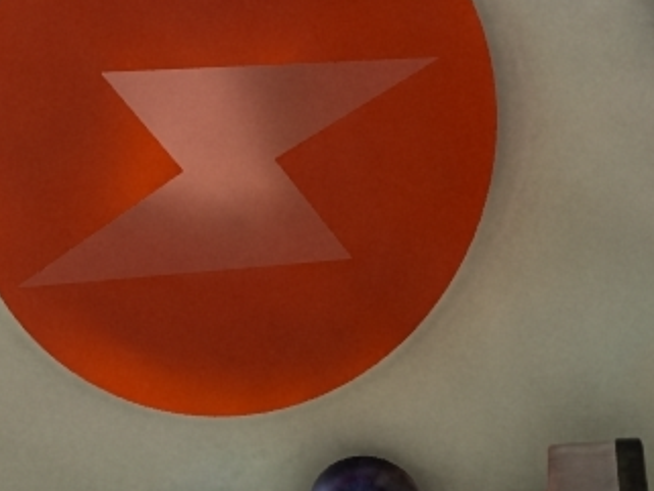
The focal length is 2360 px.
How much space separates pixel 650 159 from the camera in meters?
0.174

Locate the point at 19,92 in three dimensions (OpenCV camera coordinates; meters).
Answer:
(-0.023, -0.011, 0.175)

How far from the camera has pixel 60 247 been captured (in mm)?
178

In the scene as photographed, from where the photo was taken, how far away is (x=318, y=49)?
173 mm

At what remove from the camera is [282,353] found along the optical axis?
0.180m

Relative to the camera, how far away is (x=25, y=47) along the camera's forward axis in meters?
0.174

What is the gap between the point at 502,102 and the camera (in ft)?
0.569

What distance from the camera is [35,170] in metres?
0.177

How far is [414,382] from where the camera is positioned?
18.1cm

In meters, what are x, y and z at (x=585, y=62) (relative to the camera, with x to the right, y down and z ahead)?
(0.019, -0.013, 0.172)

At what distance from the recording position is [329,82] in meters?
0.174
